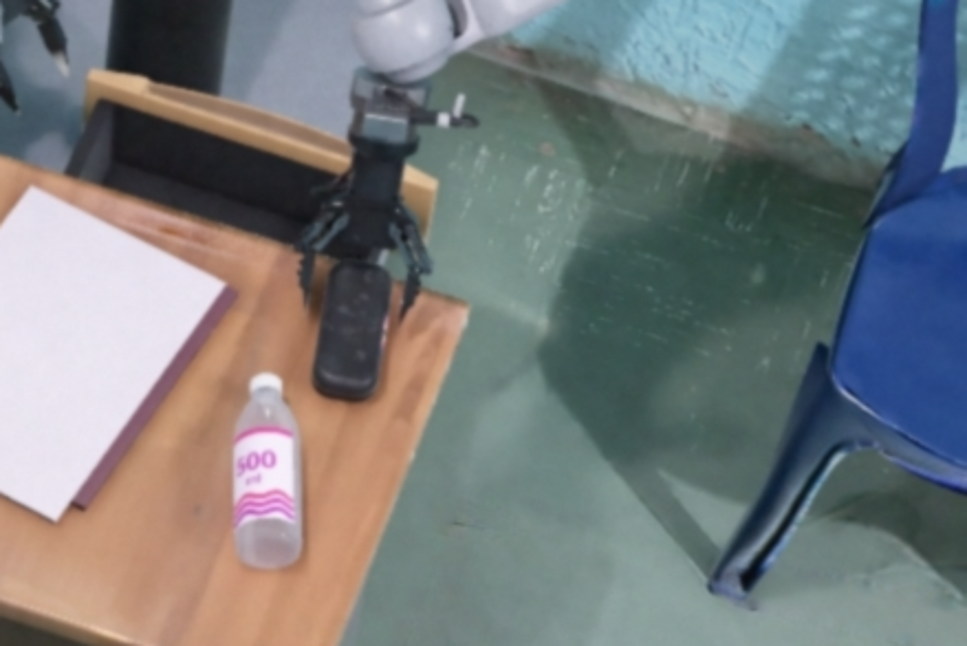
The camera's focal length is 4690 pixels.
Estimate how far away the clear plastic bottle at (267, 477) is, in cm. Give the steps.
Physical size ≈ 6.3 cm
Opposite edges: (233, 477), (301, 477)
Size in pixels = 301 − 233 = 68 px
Distance from the camera = focal length × physical size ÷ size in pixels = 4690 × 6.3 ÷ 68 = 434.5 cm
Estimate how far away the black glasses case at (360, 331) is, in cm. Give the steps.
Physical size ≈ 6.3 cm
Opposite edges: (319, 325), (385, 336)
Size in pixels = √((385 − 319)² + (336 − 325)²) = 67 px
Distance from the camera = focal length × physical size ÷ size in pixels = 4690 × 6.3 ÷ 67 = 441.0 cm
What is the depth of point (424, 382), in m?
4.479
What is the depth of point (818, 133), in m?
5.547
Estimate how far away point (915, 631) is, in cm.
519.8
